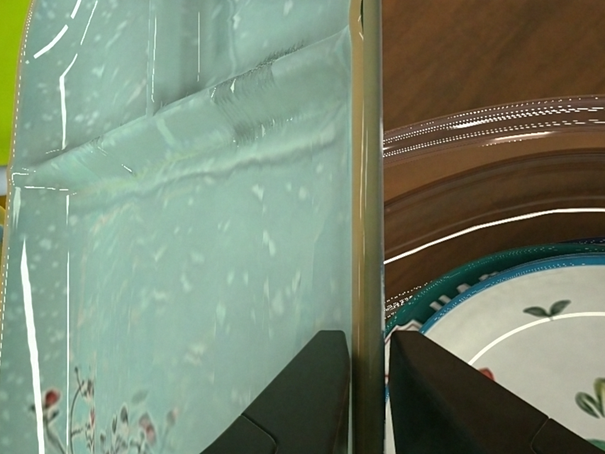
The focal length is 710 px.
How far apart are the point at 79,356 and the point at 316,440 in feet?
0.440

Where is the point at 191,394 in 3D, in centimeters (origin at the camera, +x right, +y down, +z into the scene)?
(-2.4, 3.6, 15.0)

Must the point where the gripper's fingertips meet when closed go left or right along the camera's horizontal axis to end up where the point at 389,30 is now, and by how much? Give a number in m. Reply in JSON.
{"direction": "right", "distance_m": 0.033}

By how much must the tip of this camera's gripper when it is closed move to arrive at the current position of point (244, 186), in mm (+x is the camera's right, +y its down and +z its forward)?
(-21, -30, 33)

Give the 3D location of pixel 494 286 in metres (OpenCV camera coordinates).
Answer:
(0.078, 0.024, 0.287)

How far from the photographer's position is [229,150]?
0.490ft

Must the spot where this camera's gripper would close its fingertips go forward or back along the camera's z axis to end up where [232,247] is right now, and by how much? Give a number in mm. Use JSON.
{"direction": "forward", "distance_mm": 34}

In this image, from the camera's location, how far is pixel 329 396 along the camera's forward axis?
8.1cm

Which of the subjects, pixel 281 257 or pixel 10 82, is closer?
pixel 281 257

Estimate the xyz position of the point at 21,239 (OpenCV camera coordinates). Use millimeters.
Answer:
(-79, 4, 197)

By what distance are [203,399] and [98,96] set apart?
0.096 m

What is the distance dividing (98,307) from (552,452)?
0.460 feet

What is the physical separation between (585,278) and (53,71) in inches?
8.14

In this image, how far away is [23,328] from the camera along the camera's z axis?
193 mm

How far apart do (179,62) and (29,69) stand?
0.228ft

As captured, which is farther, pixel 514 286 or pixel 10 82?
pixel 10 82

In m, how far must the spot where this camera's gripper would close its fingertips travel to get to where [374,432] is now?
0.016

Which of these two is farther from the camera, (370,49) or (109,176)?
(109,176)

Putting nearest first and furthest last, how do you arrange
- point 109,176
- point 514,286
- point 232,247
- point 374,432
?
point 374,432
point 232,247
point 109,176
point 514,286

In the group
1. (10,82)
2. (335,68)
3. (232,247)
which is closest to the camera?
(335,68)

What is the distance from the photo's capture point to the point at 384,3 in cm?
34.3

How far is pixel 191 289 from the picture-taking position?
15.4 cm

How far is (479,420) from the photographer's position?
0.246ft

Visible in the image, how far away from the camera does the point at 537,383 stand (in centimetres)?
30.0

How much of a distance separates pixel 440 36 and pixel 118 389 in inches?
9.28

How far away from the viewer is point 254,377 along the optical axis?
0.136m

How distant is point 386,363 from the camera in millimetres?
332
